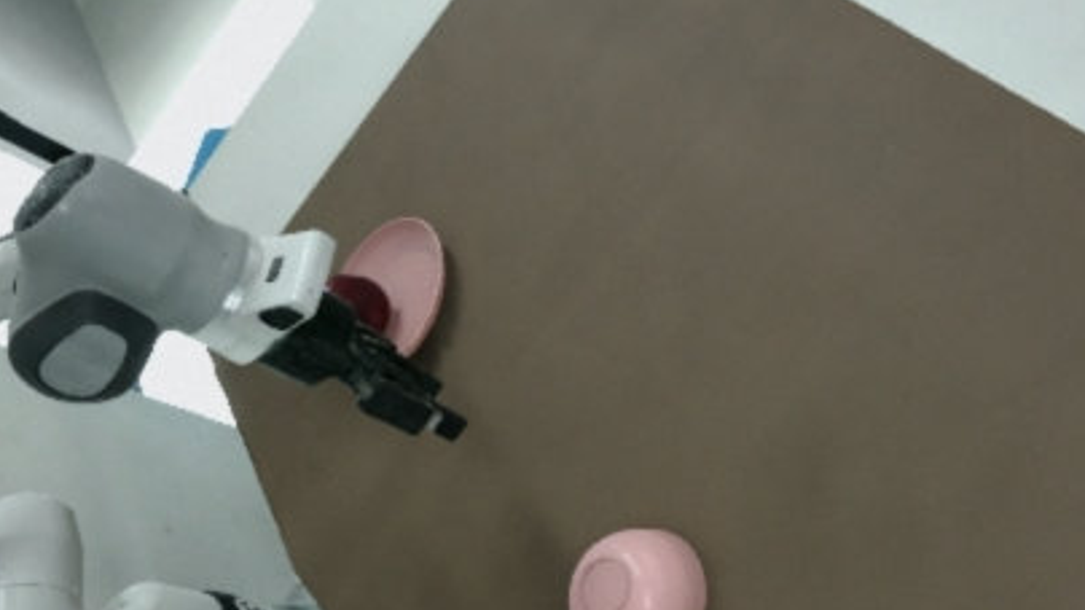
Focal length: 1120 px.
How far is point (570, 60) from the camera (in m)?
1.219
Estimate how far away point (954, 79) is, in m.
0.886
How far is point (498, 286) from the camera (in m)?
1.169
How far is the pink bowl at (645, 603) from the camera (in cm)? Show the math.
Actual size ≈ 10.9 cm
Opposite edges: (569, 603), (706, 603)
Apparent size = 706 − 569 = 137 px
Depth = focal length × actual size / apparent size = 1120 × 10.9 / 137 = 89.1 cm
